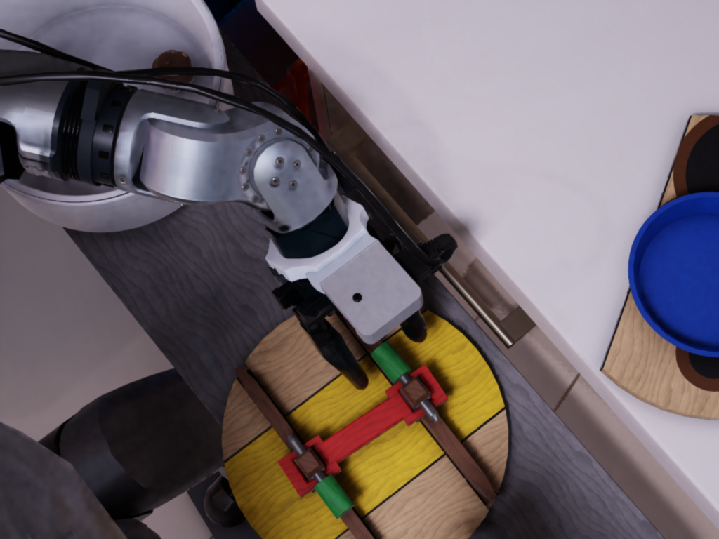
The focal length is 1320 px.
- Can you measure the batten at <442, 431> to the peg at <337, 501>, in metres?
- ~0.088 m
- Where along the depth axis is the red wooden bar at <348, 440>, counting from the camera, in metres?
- ~0.894 m
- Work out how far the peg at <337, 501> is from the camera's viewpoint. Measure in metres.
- ~0.872 m
